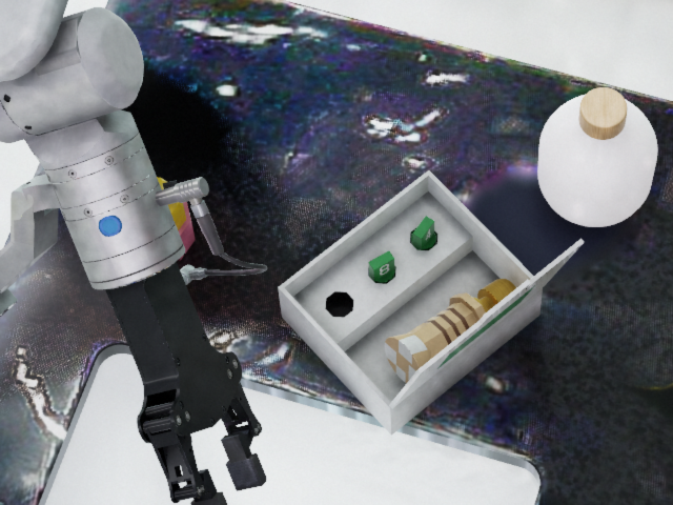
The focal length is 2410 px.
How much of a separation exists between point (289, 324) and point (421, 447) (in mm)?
117

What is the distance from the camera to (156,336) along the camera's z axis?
135.5cm

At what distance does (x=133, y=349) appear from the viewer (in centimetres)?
136.4

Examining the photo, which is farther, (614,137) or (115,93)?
(614,137)

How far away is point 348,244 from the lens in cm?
155.8

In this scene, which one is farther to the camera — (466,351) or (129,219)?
(466,351)

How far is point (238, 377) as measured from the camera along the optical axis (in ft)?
4.642

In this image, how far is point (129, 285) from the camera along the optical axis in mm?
1349

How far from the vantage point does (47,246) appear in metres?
1.390

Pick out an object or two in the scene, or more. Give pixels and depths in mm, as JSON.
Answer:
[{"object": "green peg", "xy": [381, 263], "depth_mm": 1547}, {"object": "case", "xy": [347, 337], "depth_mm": 1546}, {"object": "white bottle", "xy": [588, 170], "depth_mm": 1541}]

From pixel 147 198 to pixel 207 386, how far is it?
0.119 m

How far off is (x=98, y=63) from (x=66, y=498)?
1.262 feet

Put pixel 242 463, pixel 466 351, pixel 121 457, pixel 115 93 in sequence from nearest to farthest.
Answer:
pixel 115 93 → pixel 242 463 → pixel 466 351 → pixel 121 457

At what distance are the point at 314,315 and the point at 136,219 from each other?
9.60 inches

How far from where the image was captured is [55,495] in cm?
155.9

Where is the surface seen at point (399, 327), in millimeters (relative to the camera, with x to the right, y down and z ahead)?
(41, 49, 1568)

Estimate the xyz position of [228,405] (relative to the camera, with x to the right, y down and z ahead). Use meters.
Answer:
(-0.062, 0.089, 1.398)

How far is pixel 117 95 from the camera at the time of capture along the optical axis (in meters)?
1.313
